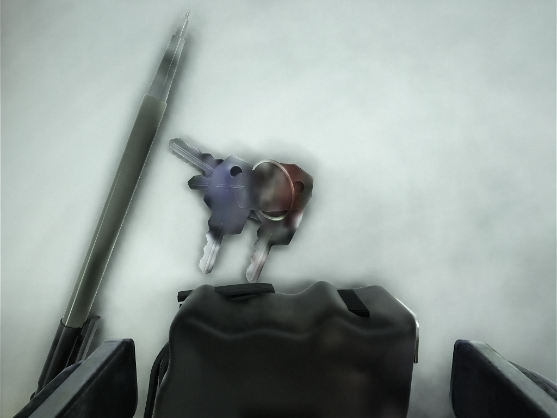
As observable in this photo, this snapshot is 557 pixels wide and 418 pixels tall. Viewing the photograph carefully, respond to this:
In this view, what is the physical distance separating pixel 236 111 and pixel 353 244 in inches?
2.33

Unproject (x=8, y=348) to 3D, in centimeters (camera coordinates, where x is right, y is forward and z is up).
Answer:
(-9.6, 12.4, -4.9)

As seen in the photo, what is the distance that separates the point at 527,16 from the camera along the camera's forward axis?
0.364ft

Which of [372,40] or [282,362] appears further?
[372,40]

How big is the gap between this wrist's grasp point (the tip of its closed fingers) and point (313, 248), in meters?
0.032

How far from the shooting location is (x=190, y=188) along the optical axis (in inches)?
4.49

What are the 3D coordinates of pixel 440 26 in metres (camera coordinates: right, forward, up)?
(0.051, 0.111, 0.058)

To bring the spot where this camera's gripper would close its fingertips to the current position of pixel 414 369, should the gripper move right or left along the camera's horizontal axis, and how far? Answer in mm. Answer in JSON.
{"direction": "right", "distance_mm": 44}

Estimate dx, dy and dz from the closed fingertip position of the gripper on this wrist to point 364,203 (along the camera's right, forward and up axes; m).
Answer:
(0.025, 0.010, 0.044)

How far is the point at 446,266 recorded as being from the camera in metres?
0.120

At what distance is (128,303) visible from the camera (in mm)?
122

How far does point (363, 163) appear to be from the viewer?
0.116 metres

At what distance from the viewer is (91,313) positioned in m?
0.123

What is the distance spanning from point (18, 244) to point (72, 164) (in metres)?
0.034

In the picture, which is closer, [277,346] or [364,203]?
[277,346]

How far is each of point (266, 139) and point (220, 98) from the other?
0.78 inches

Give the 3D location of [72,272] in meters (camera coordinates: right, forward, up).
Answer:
(-0.071, 0.121, -0.022)

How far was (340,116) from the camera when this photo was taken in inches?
4.51

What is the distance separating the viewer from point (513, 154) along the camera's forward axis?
4.56 inches

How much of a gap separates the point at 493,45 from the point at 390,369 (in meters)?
0.103

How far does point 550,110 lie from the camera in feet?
0.374

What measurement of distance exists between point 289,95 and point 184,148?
3.8 cm

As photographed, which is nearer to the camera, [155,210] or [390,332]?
[390,332]

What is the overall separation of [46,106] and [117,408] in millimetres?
94
